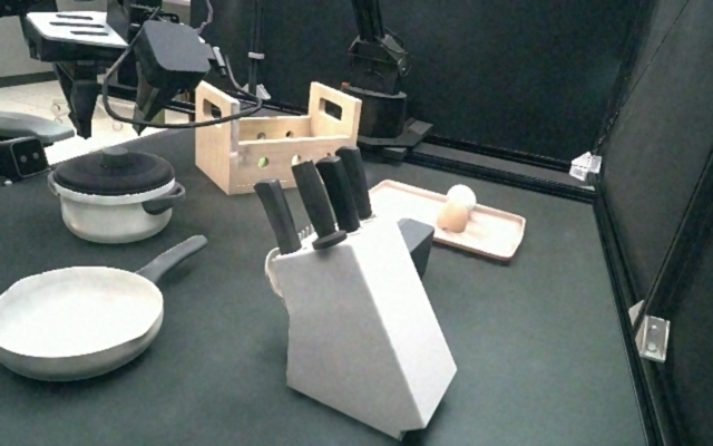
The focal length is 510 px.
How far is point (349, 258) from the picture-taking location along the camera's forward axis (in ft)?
1.057

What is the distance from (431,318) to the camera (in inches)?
14.91

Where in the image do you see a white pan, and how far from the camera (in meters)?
[48, 330], 0.405 meters

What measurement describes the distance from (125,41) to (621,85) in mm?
842

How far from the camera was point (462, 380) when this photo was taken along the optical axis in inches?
16.44

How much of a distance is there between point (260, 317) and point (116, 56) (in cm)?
26.1

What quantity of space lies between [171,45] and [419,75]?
76.7 cm

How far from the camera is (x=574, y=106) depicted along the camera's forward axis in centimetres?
99.1

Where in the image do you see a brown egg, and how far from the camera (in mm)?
(457, 220), 665 mm

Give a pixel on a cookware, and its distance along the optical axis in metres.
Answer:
(98, 175), 0.519 metres

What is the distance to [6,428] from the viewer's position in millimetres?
321

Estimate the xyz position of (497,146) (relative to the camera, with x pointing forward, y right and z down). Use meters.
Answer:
(1.059, 0.290, -0.157)

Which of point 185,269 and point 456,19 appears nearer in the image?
point 185,269

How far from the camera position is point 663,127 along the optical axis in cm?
64.8

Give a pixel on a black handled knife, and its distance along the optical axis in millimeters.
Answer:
(335, 172), 333 millimeters

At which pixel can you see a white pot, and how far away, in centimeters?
(147, 219), 54.5 centimeters

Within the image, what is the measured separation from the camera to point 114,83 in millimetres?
1094

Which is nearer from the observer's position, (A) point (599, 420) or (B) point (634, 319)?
(A) point (599, 420)

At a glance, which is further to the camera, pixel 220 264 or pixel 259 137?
pixel 259 137

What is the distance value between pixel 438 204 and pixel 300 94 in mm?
550

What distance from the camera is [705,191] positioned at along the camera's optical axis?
41.1cm

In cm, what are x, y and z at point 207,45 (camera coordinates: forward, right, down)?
(44.2, -12.8, -15.3)
